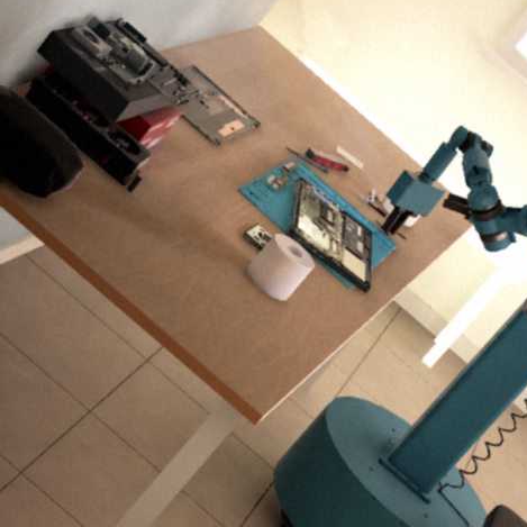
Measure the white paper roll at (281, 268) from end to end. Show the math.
Actual size ~ 10.7 cm
Edge pixels: (260, 250), (299, 283)
Apparent size = sqrt((299 - 260)**2 + (283 - 250)**2) = 51 px
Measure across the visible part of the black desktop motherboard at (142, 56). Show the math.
Actual size ~ 27.4 cm
Edge pixels: (95, 15), (189, 97)
Apparent size = sqrt((189 - 95)**2 + (97 - 15)**2) = 125 px
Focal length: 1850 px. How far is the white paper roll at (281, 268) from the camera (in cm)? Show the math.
Distance from the camera = focal length * actual size / apparent size = 1850 * 10.7 / 51 = 388.1 cm
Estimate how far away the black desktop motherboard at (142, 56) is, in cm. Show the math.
Distance from the camera = focal length * actual size / apparent size = 1850 * 27.4 / 125 = 405.5 cm
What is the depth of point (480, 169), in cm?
448.5
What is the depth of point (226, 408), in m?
3.479
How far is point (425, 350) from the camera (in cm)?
654.8
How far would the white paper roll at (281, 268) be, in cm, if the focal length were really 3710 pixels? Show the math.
Distance from the camera = focal length * actual size / apparent size = 3710 * 10.7 / 51 = 778.4 cm
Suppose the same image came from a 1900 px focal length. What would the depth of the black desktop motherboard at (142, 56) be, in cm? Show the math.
Distance from the camera = focal length * actual size / apparent size = 1900 * 27.4 / 125 = 416.5 cm
